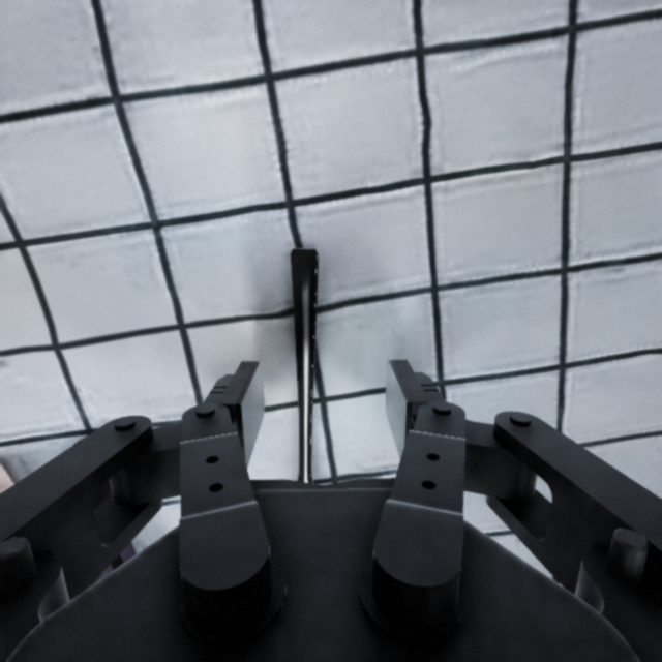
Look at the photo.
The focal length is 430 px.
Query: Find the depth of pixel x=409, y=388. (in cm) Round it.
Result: 13
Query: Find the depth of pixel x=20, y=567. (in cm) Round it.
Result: 7
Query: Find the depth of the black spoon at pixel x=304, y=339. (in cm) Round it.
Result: 16
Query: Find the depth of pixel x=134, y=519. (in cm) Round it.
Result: 10
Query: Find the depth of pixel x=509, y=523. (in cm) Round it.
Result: 11
